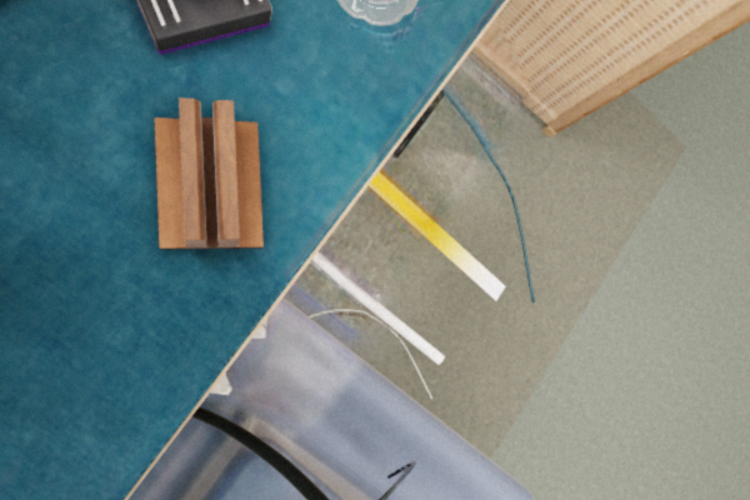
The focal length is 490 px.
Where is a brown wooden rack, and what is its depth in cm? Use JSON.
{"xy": [190, 214], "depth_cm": 30.4}
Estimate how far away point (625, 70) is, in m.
1.008
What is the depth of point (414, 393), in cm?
115.8
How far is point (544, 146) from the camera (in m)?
1.278
